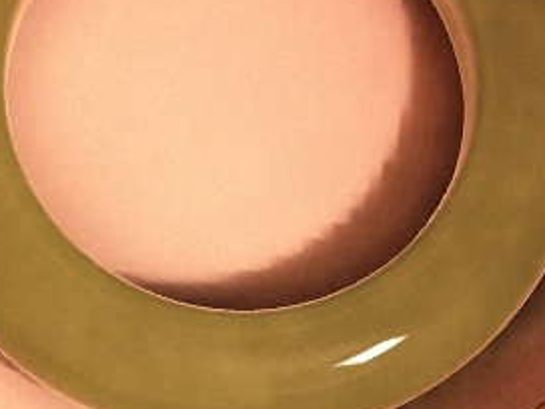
> What's the range from the camera to the spot at pixel (133, 207)? Tell me briefly.
Approximately 24.2 inches.
> Find the real distance, not the image one, between the spot at pixel (23, 355) and the spot at pixel (377, 377). Tell me briefly.
roughly 1.6 inches
> How far is the spot at pixel (43, 245) from where the picture was taken? Tell me briefly.
About 23.4 inches from the camera.
> What distance is the spot at pixel (117, 53) from the camera at? Tell me briefly.
Approximately 24.4 inches.
> Could you tell me how far apart the spot at pixel (117, 53) and the spot at pixel (155, 315) really are? Tell me briefly.
Around 1.6 inches.
> Distance of the spot at pixel (493, 245) from the lens? Tell me briefly.
Approximately 23.6 inches.
